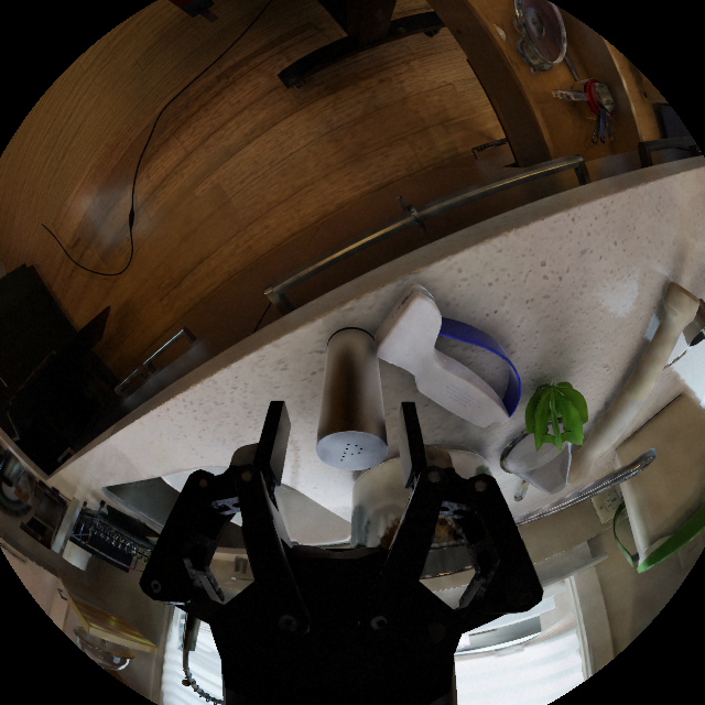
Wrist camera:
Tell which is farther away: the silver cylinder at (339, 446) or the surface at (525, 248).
The surface at (525, 248).
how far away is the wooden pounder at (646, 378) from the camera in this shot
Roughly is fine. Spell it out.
Seventeen centimetres.
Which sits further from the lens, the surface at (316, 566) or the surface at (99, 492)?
The surface at (99, 492).
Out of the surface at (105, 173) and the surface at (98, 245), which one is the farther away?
The surface at (98, 245).
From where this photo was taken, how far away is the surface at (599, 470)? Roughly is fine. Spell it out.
Thirty-four centimetres.
